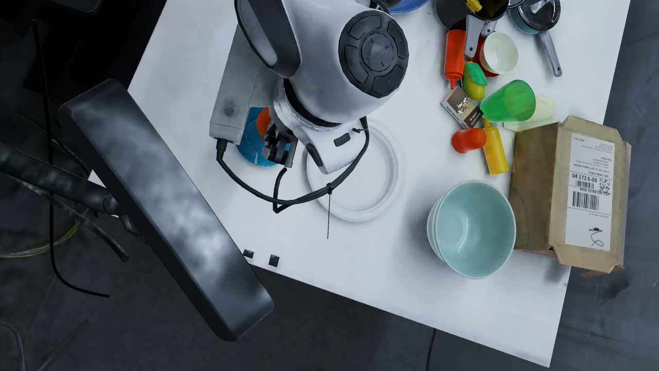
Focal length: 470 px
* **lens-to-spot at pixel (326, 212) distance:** 78.6 centimeters
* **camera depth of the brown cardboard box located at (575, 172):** 84.8 centimeters
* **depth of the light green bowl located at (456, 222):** 86.6 centimeters
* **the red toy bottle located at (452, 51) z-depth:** 86.9 centimeters
